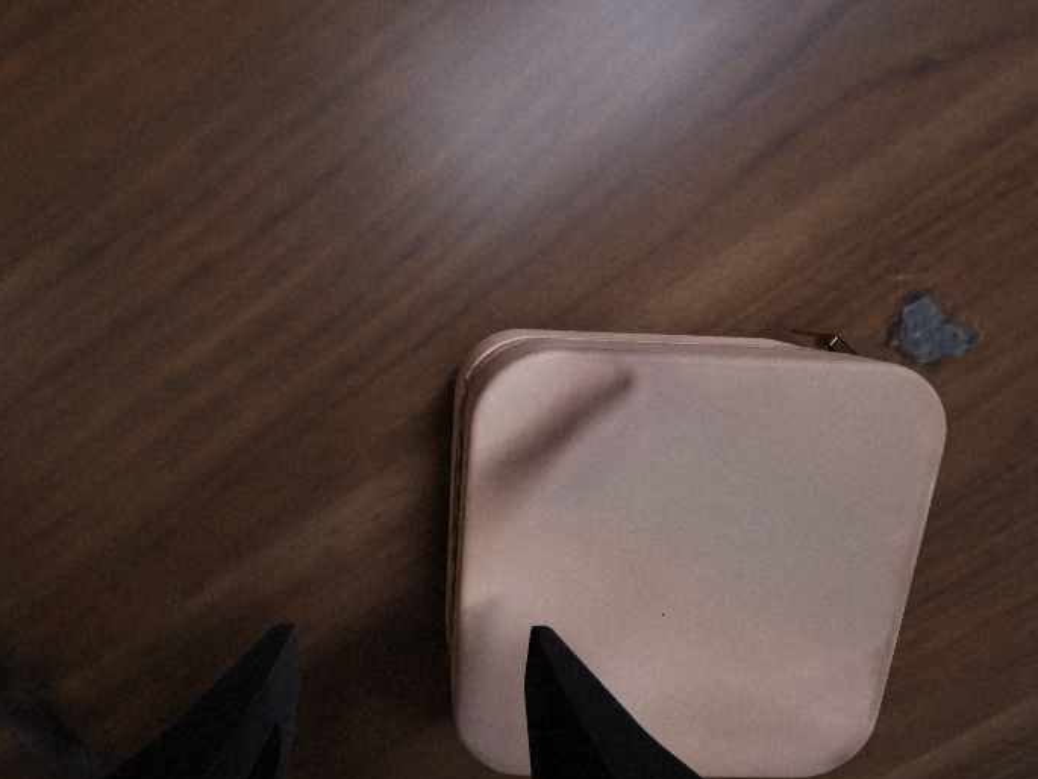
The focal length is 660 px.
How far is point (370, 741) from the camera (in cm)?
20.1
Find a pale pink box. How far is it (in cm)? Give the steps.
Pixel: (743, 505)
Edges: (447, 550), (918, 554)
Apparent span = √((918 - 447)² + (554 - 550)²) = 471 px
Physical span ≈ 9.9 cm
Depth = focal length × physical span / apparent span = 660 × 9.9 / 471 = 13.9 cm
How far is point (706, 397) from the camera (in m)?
0.127
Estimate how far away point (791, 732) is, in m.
0.148
